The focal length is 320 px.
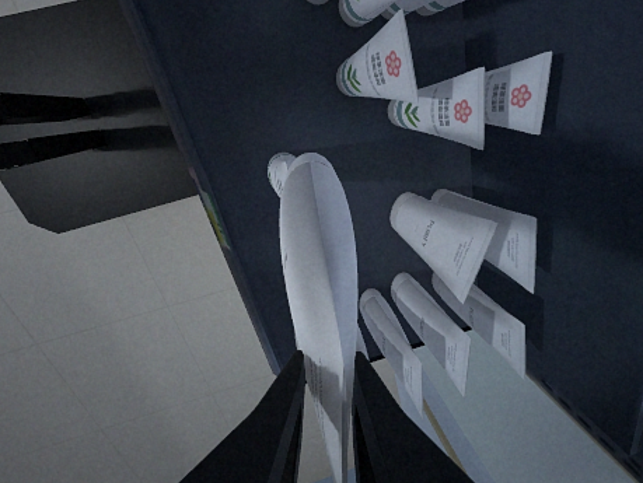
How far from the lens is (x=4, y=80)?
3.142ft

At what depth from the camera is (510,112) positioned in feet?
0.890

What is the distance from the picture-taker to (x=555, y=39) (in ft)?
0.838

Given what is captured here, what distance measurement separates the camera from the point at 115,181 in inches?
43.56

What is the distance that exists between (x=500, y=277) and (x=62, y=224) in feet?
4.346

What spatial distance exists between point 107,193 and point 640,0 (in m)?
1.302

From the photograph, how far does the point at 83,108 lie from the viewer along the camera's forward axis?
3.240 feet

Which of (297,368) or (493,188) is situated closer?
(297,368)

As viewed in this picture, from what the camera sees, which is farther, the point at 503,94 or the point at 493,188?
the point at 493,188

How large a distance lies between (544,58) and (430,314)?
261 mm

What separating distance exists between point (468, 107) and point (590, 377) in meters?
0.303

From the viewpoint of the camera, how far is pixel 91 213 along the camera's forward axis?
1.132 m

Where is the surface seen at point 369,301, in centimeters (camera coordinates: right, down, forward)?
(6.5, 8.1, 43.7)

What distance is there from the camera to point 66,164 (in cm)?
106.4

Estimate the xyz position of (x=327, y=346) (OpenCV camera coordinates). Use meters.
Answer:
(0.001, 0.021, 0.066)

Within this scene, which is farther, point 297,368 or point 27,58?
point 27,58

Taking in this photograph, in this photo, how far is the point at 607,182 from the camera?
24.8 cm
